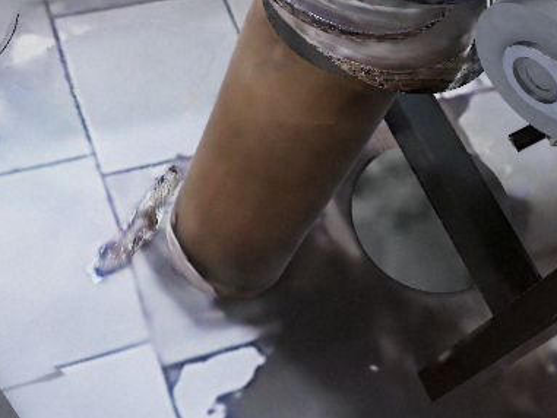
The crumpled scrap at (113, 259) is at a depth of 135 centimetres.
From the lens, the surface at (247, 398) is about 132 centimetres away.
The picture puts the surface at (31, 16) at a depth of 150 centimetres.
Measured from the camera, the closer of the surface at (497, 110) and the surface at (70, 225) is the surface at (70, 225).
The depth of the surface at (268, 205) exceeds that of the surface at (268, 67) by 18 centimetres.
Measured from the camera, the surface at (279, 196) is 112 centimetres away.
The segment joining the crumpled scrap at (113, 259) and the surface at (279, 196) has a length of 34 centimetres.
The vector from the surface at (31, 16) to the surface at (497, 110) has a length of 81 centimetres.
